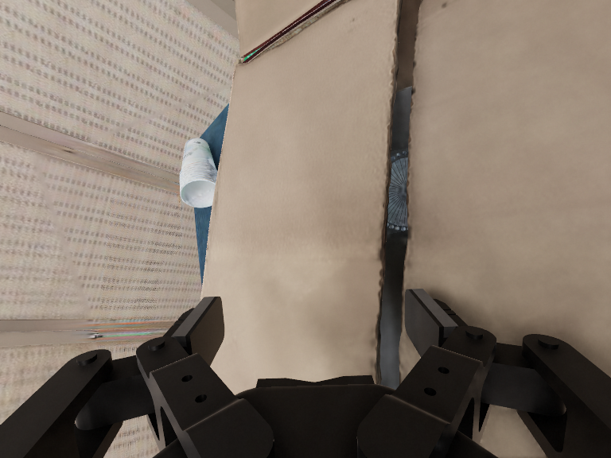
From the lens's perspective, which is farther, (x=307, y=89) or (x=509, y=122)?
(x=307, y=89)

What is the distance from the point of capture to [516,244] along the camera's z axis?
0.400 ft

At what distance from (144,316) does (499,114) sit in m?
1.128

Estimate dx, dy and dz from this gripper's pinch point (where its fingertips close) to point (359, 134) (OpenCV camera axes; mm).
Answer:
(27, -91, 23)

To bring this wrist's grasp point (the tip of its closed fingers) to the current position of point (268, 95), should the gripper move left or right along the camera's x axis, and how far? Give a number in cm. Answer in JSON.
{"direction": "left", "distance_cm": 3.3}

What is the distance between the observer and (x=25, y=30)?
1.940 feet

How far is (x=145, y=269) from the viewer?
0.977m

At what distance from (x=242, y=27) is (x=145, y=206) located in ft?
2.590

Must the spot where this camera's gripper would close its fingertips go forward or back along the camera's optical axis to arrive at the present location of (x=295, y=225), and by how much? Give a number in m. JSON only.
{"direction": "forward", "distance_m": 0.044}

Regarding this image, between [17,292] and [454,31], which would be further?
[17,292]

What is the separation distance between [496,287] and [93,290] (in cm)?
103.7

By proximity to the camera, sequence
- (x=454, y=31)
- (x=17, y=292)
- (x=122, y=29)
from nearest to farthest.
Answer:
(x=454, y=31) → (x=122, y=29) → (x=17, y=292)

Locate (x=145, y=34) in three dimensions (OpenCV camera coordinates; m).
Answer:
(-0.362, -0.442, 0.690)

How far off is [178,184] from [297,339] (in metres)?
0.926

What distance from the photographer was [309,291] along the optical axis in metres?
0.174

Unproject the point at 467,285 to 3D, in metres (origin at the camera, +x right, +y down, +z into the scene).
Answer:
(0.070, 0.024, 0.131)

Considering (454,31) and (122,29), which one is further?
(122,29)

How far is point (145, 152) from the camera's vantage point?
0.862 m

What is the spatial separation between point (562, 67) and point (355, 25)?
0.119 m

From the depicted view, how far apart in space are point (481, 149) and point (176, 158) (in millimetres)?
932

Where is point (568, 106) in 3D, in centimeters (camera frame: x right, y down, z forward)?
(10.4, -4.8, 12.0)

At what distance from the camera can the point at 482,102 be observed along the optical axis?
14.5cm

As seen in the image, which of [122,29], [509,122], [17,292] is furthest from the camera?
[17,292]

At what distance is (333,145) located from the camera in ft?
0.604

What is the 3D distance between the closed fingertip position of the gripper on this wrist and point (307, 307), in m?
0.026

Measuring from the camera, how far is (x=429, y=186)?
0.154 meters

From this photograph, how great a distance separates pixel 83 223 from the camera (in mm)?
820
